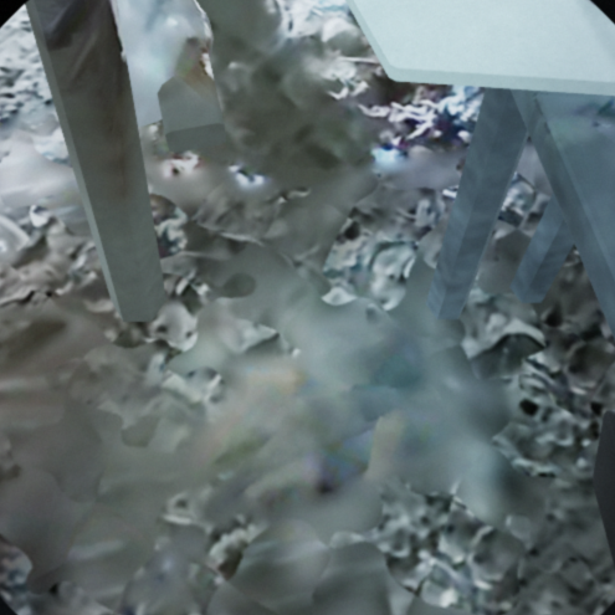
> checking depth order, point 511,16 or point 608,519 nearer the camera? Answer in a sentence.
Point 608,519 is closer to the camera.
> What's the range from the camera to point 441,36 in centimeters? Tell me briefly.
Estimated at 52.3 cm.
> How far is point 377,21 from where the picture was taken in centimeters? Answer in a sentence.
It's 52.9 cm away.
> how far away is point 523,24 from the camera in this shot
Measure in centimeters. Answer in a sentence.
Point 523,24 sits about 52.8 cm away.
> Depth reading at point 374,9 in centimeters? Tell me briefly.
Roughly 53.3 cm.
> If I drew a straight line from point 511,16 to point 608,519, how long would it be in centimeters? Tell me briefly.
Looks like 46.2 cm.
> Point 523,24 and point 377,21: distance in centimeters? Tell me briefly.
Roughly 9.1 cm.
